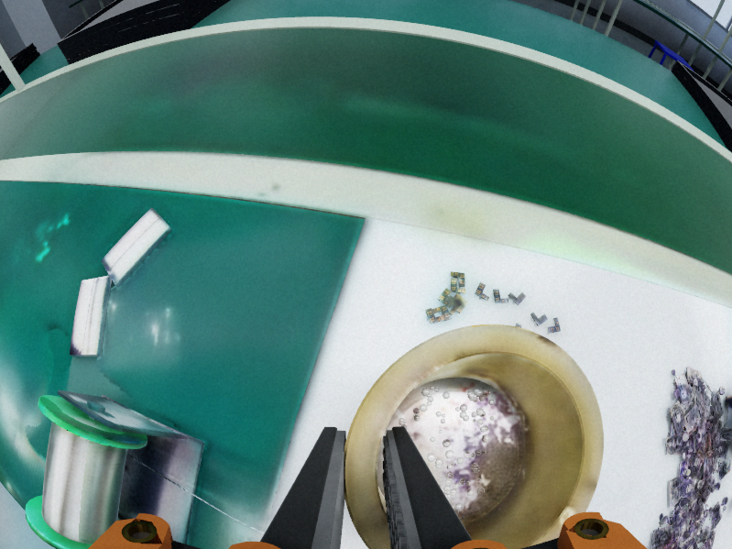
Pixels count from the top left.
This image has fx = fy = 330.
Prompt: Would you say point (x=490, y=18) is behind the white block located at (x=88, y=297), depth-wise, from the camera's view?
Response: Yes

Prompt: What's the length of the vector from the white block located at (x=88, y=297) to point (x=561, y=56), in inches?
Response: Roughly 27.6in.

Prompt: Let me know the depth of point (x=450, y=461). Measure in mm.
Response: 123mm from the camera.

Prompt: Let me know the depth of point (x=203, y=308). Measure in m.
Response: That's 0.206m.

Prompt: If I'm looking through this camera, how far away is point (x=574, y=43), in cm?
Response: Looks like 43.6cm.

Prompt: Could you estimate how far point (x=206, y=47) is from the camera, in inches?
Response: Close to 15.5in.

